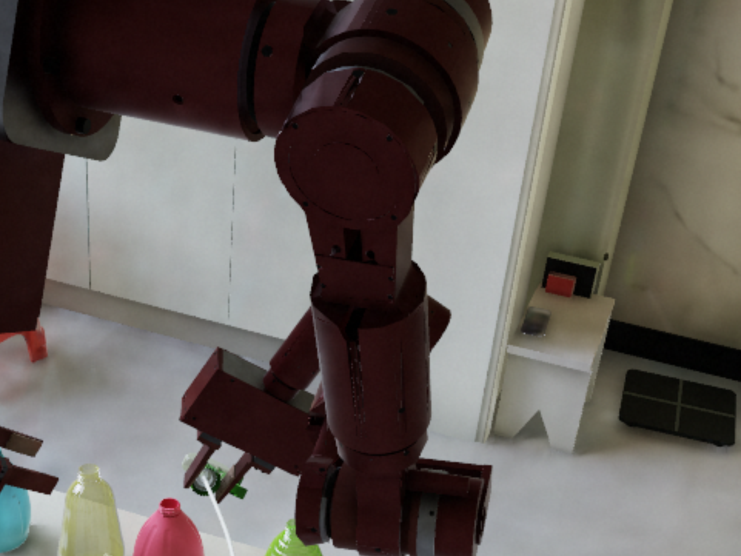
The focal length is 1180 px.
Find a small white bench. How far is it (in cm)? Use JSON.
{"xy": [563, 364], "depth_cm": 246.3}
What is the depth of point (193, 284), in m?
2.763
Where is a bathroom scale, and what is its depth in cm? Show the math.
Pixel: (675, 405)
Edge pixels: (622, 395), (736, 420)
Size in pixels = √((736 - 622)² + (420 - 395)²) = 117 px
True size ≈ 26.7 cm
Distance = focal length × true size / size in pixels = 1180 × 26.7 / 117 = 269.3 cm
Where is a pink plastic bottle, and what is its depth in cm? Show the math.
Pixel: (159, 547)
Edge pixels: (132, 553), (204, 553)
Size in pixels = 204 - 132 = 72 px
True size ≈ 8.8 cm
Distance = focal length × true size / size in pixels = 1180 × 8.8 / 72 = 144.2 cm
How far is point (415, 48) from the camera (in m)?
0.645
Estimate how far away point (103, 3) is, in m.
0.681
